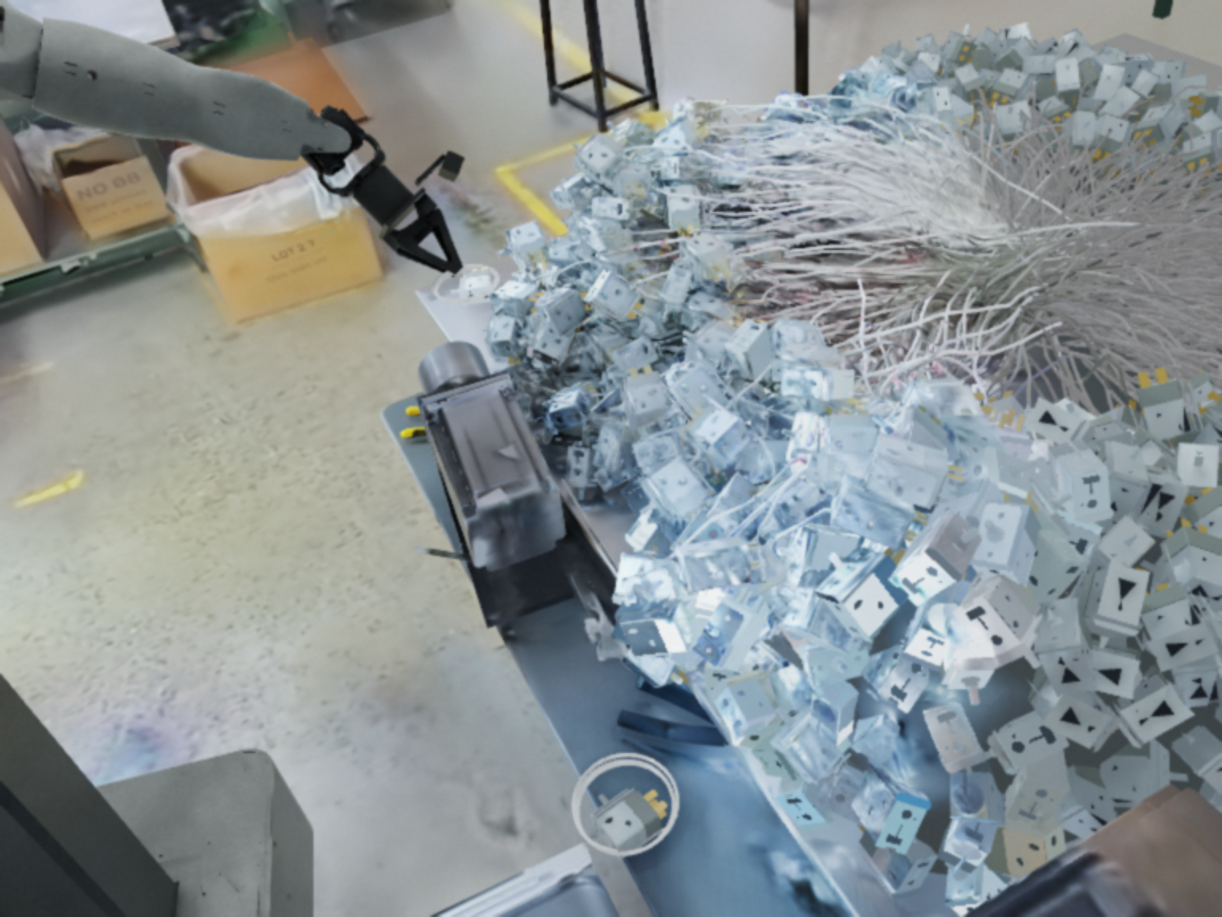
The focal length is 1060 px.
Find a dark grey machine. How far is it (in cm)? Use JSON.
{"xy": [503, 460], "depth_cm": 90.3}
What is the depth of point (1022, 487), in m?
0.630
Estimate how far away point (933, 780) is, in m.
0.637
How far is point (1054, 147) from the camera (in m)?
1.203
